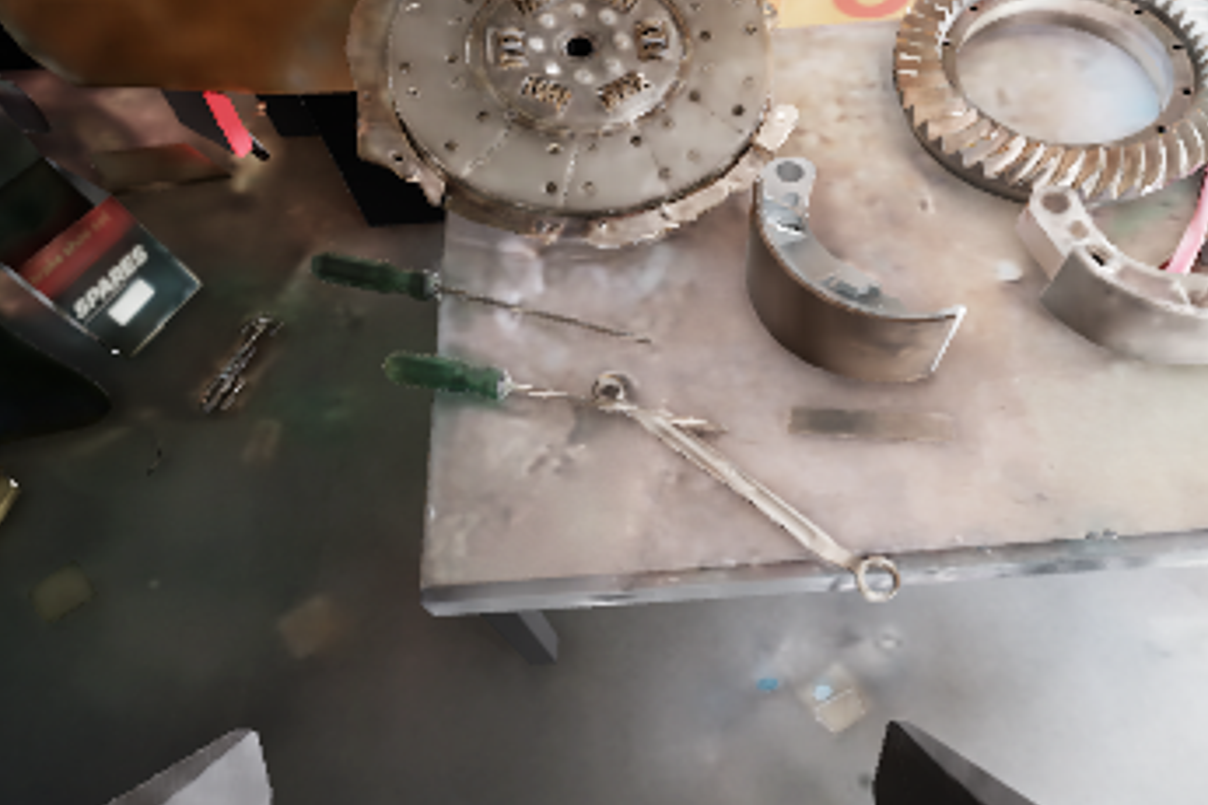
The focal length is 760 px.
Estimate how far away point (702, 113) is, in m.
0.591
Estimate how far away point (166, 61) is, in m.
0.808
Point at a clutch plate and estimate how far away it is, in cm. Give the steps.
Position in the image: (621, 141)
Opposite edges: (388, 63), (772, 63)
Span in the image = 772 − 388 = 384 px
Actual span ≈ 30.4 cm
Depth = focal length × actual span ÷ span in the image = 760 × 30.4 ÷ 384 = 60.2 cm
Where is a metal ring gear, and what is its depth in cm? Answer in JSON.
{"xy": [1139, 1], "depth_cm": 65.6}
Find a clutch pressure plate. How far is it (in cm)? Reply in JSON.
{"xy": [365, 64], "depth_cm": 61.5}
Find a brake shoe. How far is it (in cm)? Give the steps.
Position in the image: (842, 316)
Opposite edges: (749, 208), (926, 377)
Span in the image = √((926 − 749)² + (377 − 208)²) = 245 px
Actual span ≈ 17.8 cm
Depth = focal length × actual span ÷ span in the image = 760 × 17.8 ÷ 245 = 55.2 cm
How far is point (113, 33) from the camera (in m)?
0.776
